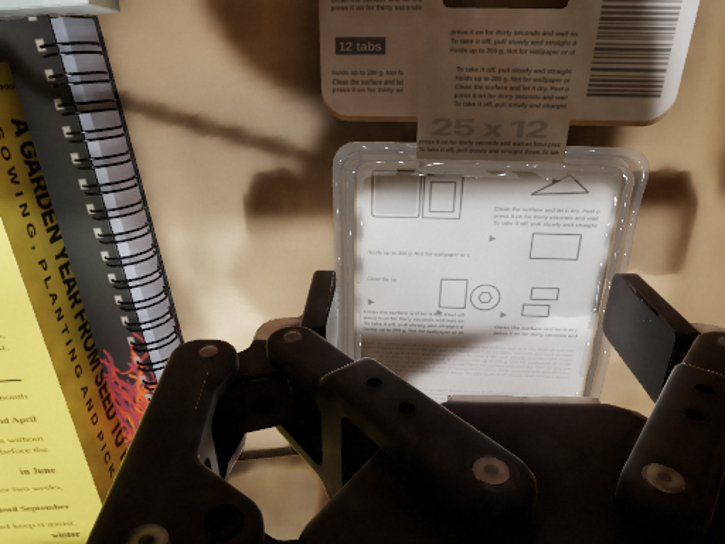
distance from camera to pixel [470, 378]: 7.0 in.
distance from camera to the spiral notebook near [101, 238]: 6.8 in.
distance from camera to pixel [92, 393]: 7.3 in.
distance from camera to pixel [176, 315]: 7.7 in.
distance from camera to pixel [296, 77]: 6.3 in.
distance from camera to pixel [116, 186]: 6.6 in.
